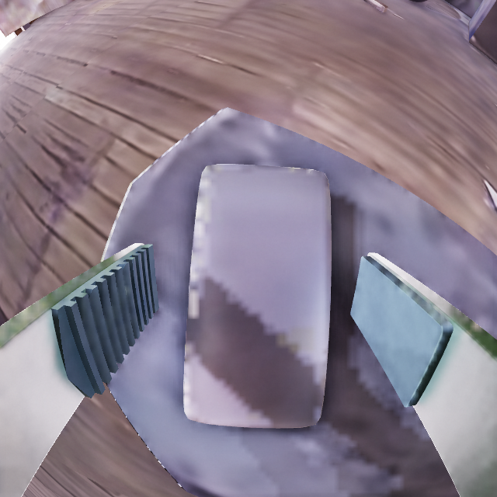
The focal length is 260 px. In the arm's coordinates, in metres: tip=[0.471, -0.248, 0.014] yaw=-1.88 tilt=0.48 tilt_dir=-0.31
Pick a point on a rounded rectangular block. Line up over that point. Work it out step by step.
Rounded rectangular block: at (279, 262)
Spot straight below the gripper: (254, 284)
Gap right in the image ≈ 0.009 m
Gap up in the image ≈ 0.008 m
Image right, in the arm's axes = (cos(yaw), sin(yaw)) = (cos(-1.88), sin(-1.88)) = (-0.304, -0.953)
Image up, in the arm's axes = (-sin(yaw), cos(yaw)) = (0.953, -0.304)
Move = gap right × image right + gap up × image up = 0.009 × (-0.304, -0.953) + 0.008 × (0.953, -0.304) = (0.005, -0.011) m
Goal = tip + move = (0.471, -0.248) + (0.005, -0.011) = (0.476, -0.259) m
Distance to move = √(0.005² + (-0.011)²) = 0.012 m
Lined up before the move (within 0.02 m)? 0.012 < 0.02, so yes
